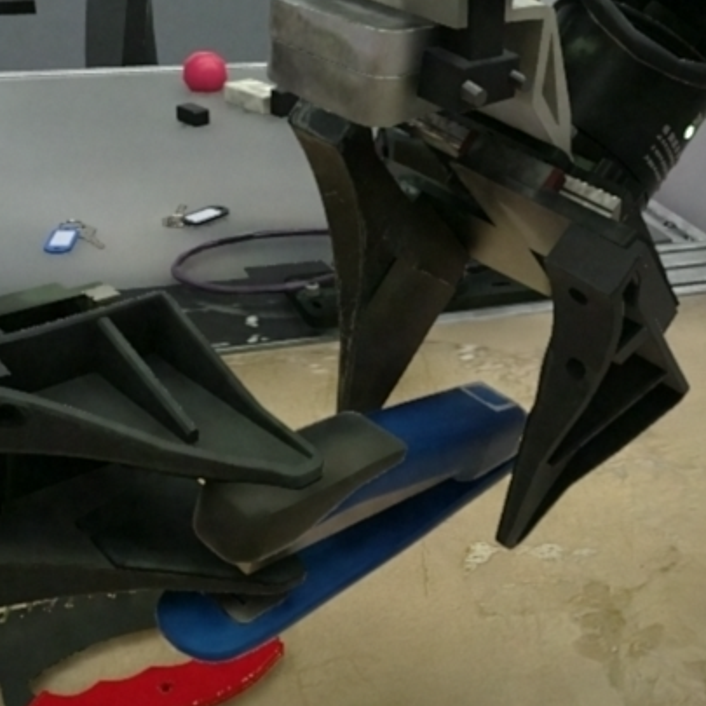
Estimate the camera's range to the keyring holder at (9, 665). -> About 48.2 cm.
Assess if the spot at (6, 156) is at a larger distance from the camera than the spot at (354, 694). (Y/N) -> Y.
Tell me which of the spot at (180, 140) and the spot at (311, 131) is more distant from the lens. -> The spot at (180, 140).
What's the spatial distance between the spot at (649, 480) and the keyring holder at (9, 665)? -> About 36.0 cm.
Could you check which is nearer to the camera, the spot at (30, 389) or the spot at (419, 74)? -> The spot at (419, 74).
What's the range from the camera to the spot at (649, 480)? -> About 63.1 cm.
